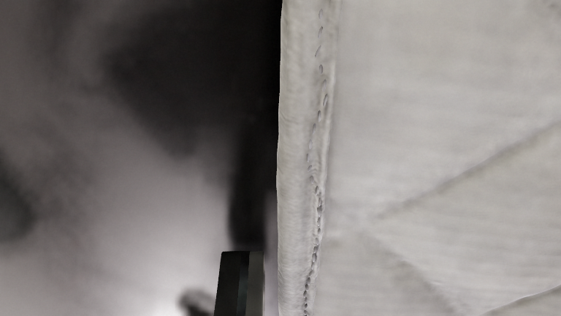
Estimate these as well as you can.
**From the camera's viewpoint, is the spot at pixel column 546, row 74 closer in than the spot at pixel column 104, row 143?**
yes

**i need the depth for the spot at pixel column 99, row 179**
From where the picture was taken, the spot at pixel column 99, row 179 is about 10.6 cm away.

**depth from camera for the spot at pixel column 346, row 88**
The spot at pixel column 346, row 88 has a depth from the camera of 7.9 cm.

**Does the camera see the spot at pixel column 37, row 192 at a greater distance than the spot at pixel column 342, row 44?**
yes

